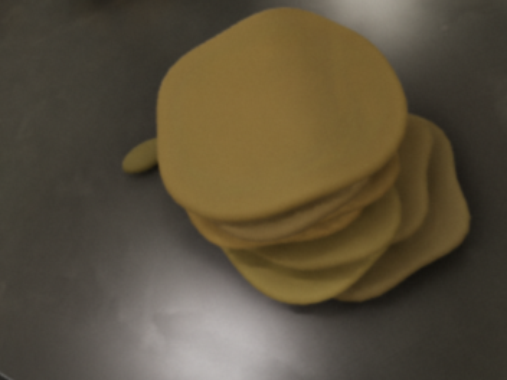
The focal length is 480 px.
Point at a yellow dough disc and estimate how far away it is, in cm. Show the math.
Position in the image: (298, 118)
Edge pixels: (157, 158), (390, 65)
Size in pixels = sqrt((390 - 157)**2 + (158 - 65)**2) = 251 px
Real size ~ 7.3 cm
Depth = focal length * real size / size in pixels = 480 * 7.3 / 251 = 14.0 cm
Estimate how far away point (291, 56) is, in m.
0.149
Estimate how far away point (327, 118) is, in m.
0.136
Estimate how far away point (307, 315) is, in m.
0.152
